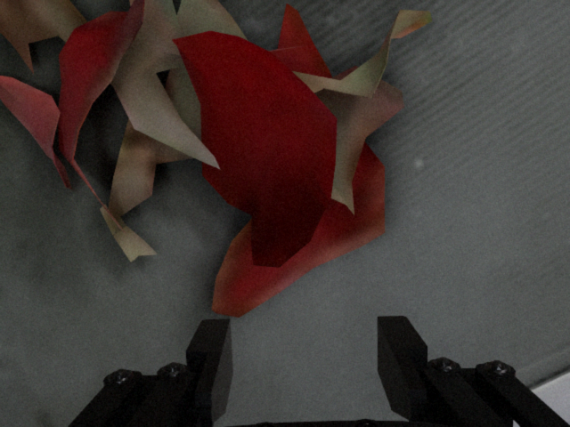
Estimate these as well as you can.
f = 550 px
The estimated distance from the leather offcut near 289,182 to pixel 411,59 is 2 inches.
The distance between the lens and the leather offcut near 289,182 is 6 inches.
From the lens, pixel 466,63 is about 7 inches away.
Measured from the camera, pixel 479,318 is 7 inches away.
